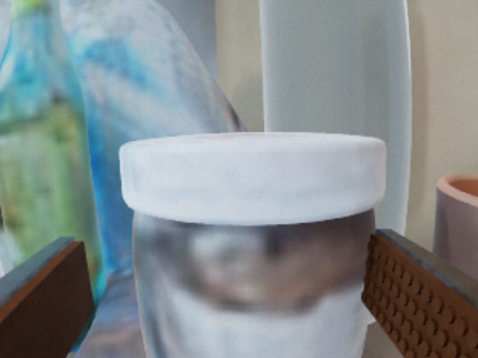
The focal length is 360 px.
Question: Which is nearer the fingertip pads, the surface at (13, 218) or the surface at (97, 68)?
A. the surface at (13, 218) B. the surface at (97, 68)
Answer: A

